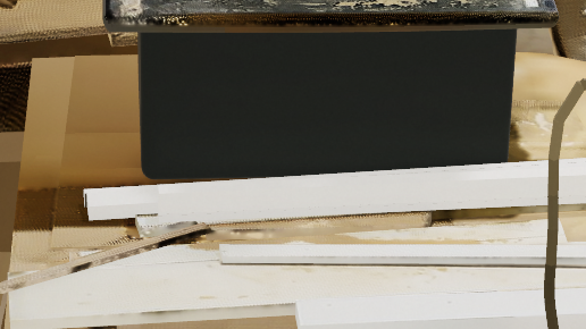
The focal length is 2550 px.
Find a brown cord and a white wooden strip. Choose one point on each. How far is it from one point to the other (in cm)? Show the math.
Brown cord: pixel (552, 195), depth ≈ 223.8 cm
White wooden strip: pixel (189, 208), depth ≈ 281.4 cm
Offset across the image ≈ 36.1 cm
Depth offset = 281.4 - 223.8 = 57.6 cm
Straight-line distance = √(offset across the image² + depth offset²) = √(36.1² + 57.6²) = 68.0 cm
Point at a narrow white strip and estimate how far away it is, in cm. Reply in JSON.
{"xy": [432, 254], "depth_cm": 275.8}
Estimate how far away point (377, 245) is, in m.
2.77
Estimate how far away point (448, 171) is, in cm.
292.3
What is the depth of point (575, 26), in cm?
393.4
